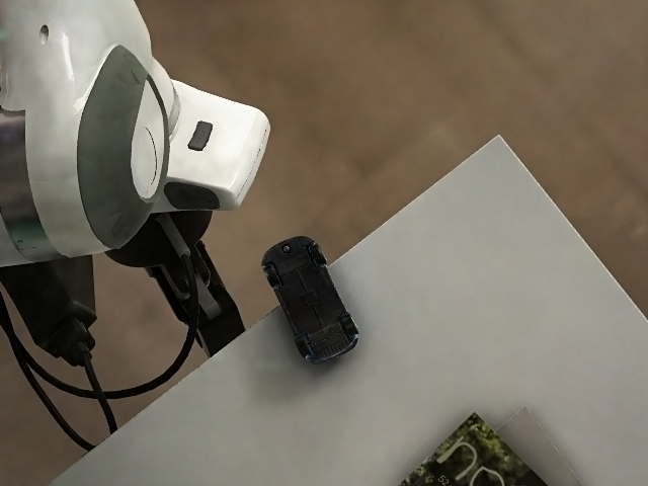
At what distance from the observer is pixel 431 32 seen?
190.7cm

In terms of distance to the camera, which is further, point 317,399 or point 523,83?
point 523,83

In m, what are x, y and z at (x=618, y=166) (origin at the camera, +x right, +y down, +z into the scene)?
(0.237, -0.062, 1.877)

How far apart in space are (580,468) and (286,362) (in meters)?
0.170

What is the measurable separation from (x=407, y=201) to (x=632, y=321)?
2.114ft

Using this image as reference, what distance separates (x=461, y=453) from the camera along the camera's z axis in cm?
124.4

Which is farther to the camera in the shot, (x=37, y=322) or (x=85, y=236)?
(x=37, y=322)

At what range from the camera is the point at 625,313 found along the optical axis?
4.132 feet

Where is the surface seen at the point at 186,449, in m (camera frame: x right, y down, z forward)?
(-0.075, 0.113, 1.274)

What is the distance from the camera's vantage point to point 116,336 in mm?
1901

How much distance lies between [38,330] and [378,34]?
2.184 ft

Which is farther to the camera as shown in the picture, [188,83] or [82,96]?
[188,83]

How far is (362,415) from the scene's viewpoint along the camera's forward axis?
1267mm

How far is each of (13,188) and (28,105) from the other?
0.044m

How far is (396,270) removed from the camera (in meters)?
1.275

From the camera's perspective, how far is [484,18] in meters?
1.904

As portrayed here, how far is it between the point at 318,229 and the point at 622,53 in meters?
0.285

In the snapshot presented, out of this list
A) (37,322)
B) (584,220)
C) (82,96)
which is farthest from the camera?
(584,220)

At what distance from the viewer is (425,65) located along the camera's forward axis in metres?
1.904

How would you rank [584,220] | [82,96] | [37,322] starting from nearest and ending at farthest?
1. [82,96]
2. [37,322]
3. [584,220]

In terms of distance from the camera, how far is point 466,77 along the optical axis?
6.230 feet

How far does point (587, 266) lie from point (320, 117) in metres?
0.669

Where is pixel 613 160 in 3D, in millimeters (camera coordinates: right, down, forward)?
(233, -67, 1878)
